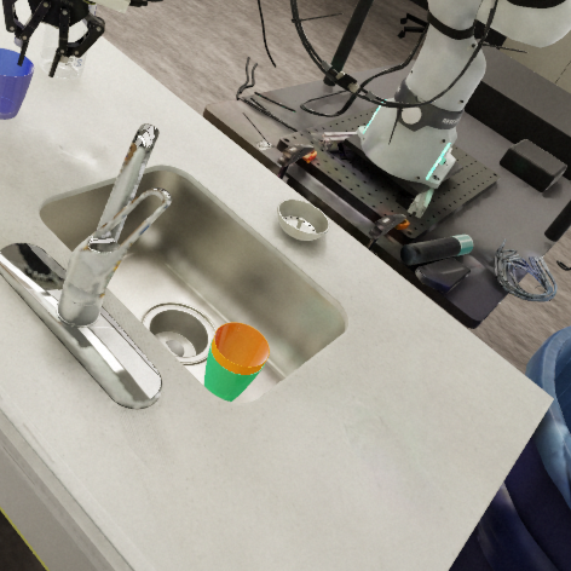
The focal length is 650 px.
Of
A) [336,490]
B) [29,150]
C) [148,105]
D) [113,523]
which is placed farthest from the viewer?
[148,105]

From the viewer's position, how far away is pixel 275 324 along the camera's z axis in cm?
99.8

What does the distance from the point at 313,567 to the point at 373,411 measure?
216 mm

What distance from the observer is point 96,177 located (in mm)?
898

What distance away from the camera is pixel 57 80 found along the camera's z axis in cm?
103.7

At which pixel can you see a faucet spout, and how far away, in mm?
[120,189], 718 mm

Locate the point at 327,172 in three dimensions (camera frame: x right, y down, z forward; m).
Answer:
(0.073, -0.200, 1.152)

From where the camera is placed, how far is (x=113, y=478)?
0.60 meters

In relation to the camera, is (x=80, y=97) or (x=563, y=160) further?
(x=563, y=160)

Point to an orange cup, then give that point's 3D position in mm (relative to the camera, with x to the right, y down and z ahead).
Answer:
(236, 347), at (-69, 87, 916)

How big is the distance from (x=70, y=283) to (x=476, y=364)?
1.846ft

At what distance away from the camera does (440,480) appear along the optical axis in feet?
2.47

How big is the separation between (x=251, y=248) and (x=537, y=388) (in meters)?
0.45

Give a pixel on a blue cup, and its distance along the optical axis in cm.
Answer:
(4, 102), 88.2 cm

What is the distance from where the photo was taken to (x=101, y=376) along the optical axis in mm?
658

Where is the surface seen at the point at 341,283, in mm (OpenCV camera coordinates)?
(80, -3, 941)

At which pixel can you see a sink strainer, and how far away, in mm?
[305,224], 1012 mm

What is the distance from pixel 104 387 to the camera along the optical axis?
659 mm

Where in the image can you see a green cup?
(230, 384)

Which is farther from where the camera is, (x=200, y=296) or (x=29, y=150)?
(x=200, y=296)

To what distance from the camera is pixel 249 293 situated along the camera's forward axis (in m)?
1.01

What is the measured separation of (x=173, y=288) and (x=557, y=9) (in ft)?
2.31
